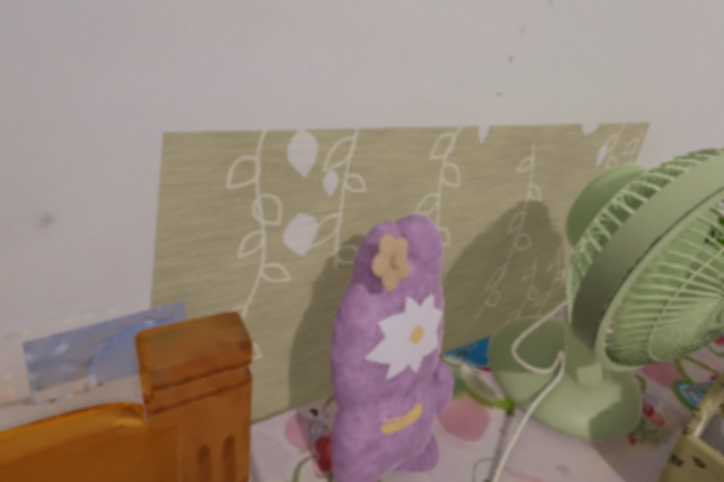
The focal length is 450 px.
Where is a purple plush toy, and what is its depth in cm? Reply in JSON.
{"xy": [380, 414], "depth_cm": 37.1}
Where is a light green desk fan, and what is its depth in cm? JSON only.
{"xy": [668, 269], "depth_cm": 35.5}
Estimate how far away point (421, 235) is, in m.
0.399
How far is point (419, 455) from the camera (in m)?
0.435
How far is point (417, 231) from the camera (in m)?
0.399
